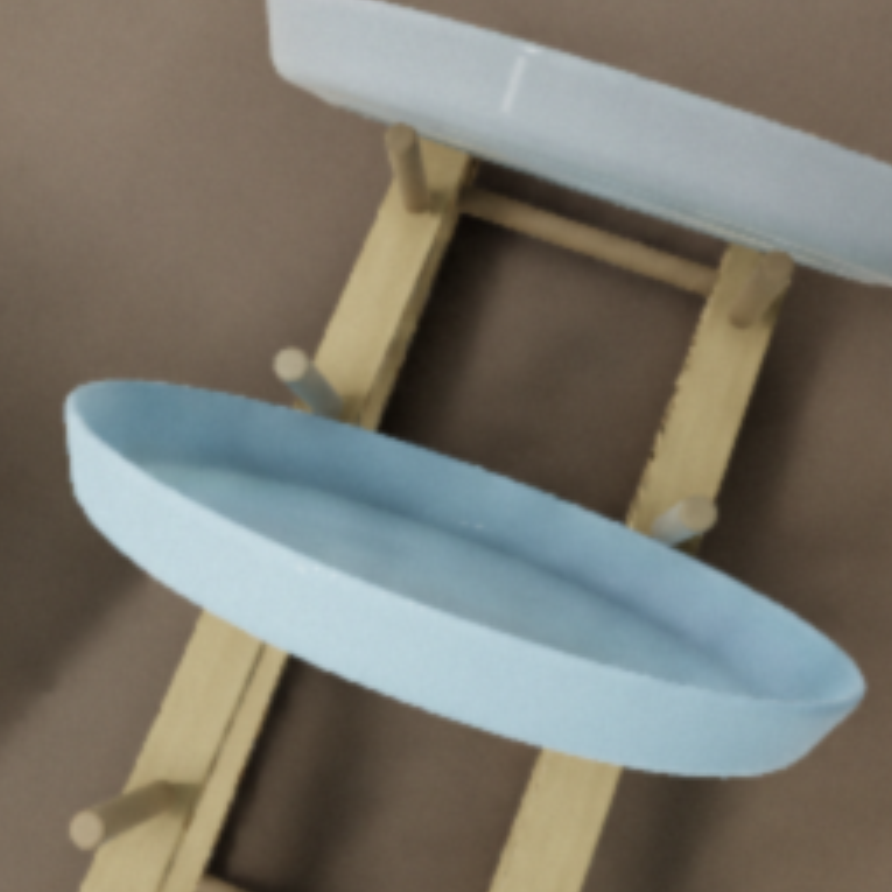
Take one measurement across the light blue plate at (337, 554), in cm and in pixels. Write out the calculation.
Actual size ≈ 15.9 cm
Opposite edges: (66, 443), (832, 730)
Size in the image = √((832 - 66)² + (730 - 443)²) = 818 px
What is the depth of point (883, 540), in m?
0.51
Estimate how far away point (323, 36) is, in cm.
38.9
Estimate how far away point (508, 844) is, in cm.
50.3
